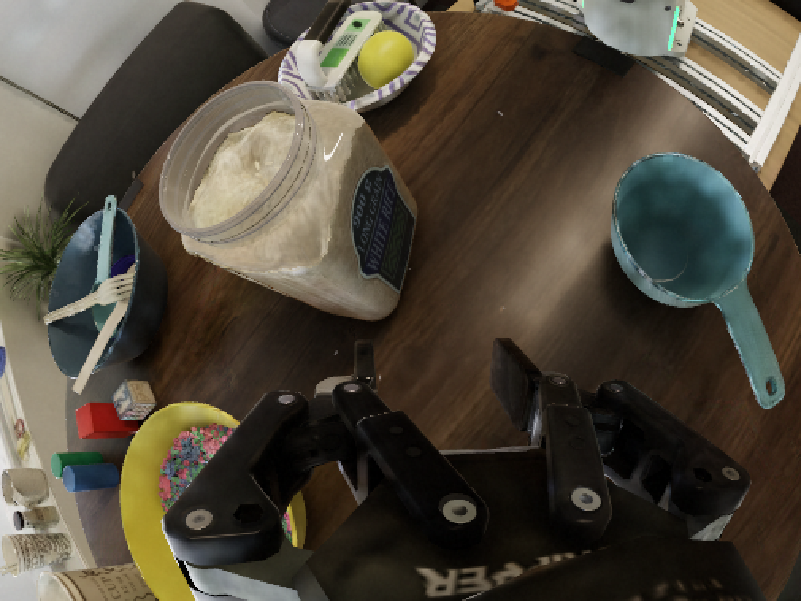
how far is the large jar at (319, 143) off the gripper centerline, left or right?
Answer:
4.8 cm left to line up with the large jar at (319, 143).
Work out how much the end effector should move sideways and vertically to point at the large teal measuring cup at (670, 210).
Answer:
Slide 18.2 cm right and 7.2 cm up.
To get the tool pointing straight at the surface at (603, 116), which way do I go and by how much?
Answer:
Move 15.8 cm right and 13.6 cm up.
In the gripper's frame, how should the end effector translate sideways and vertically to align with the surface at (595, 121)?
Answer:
To line the gripper up with the surface at (595, 121) in its own frame, it should move 15.1 cm right and 13.0 cm up.
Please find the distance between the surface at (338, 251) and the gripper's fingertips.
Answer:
approx 7.3 cm
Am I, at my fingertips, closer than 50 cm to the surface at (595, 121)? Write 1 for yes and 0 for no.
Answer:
1
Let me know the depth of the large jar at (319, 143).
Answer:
About 18.1 cm.
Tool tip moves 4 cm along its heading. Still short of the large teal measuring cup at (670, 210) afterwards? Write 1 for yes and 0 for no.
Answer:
1
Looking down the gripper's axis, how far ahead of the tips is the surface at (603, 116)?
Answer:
About 14.9 cm.
